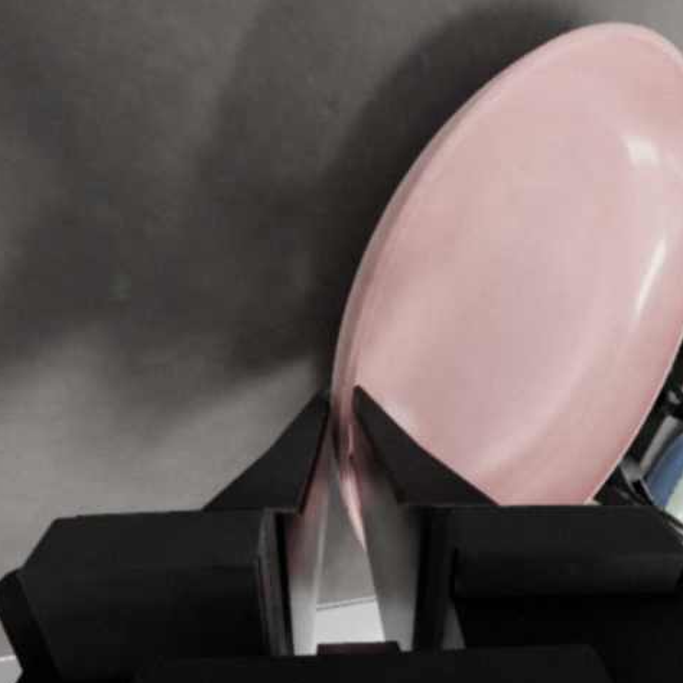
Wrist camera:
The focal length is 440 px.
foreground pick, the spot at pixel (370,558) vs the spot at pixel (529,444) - the spot at pixel (370,558)
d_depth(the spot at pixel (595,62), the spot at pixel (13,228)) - 46 millimetres
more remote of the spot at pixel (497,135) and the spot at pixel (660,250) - the spot at pixel (660,250)
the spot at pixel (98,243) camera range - 94 millimetres
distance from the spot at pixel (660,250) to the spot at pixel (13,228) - 242 millimetres
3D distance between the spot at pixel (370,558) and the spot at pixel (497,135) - 124 millimetres
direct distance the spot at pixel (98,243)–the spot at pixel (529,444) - 199 millimetres
